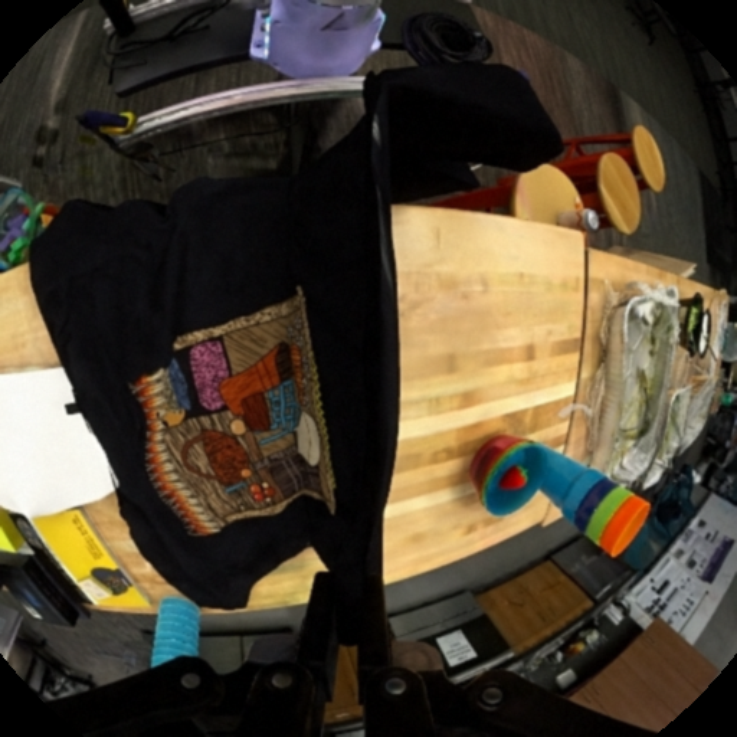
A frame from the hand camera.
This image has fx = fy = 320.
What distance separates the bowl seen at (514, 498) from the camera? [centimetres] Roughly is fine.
45 cm
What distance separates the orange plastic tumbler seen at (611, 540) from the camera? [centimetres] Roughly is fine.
29 cm
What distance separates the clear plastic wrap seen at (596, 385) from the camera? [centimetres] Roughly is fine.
50 cm
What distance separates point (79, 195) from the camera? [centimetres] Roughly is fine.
85 cm
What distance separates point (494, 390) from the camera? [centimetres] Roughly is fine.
43 cm
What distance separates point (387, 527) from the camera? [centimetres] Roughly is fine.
44 cm
